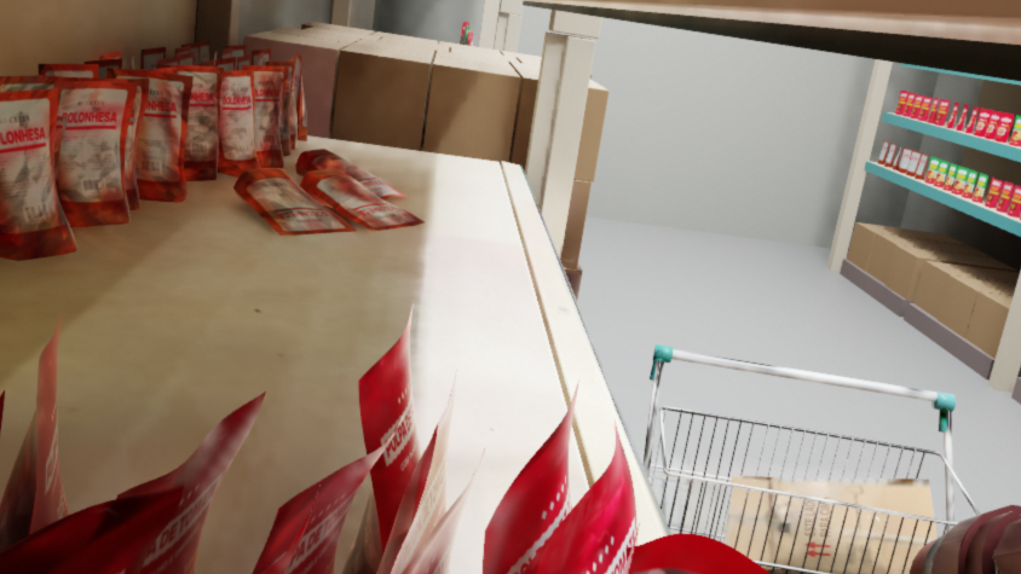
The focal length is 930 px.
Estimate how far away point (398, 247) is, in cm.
127.8
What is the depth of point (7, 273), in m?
0.95
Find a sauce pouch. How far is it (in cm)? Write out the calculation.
Pixel: (29, 203)
Endpoints: (7, 91), (27, 259)
Size in the image = sqrt((27 - 7)^2 + (259 - 91)^2) = 169 px
True size ≈ 17.8 cm
Depth = focal length * true size / size in the image = 930 * 17.8 / 169 = 98.0 cm
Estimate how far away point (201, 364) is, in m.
0.81
